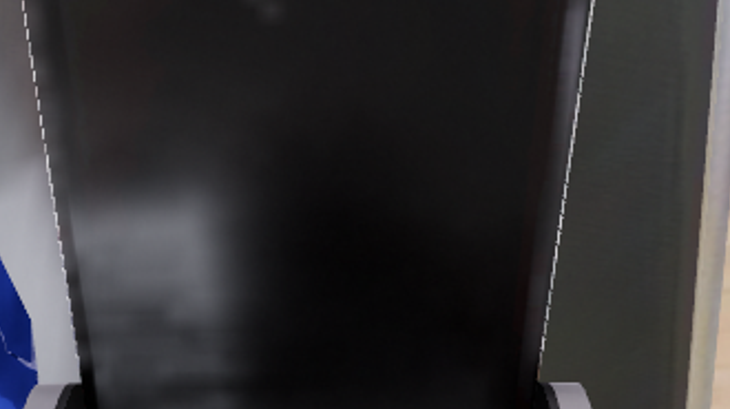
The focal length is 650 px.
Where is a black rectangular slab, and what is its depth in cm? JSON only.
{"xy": [228, 63], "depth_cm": 9.0}
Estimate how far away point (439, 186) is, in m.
0.097
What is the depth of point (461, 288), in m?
0.103
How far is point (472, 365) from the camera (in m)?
0.108
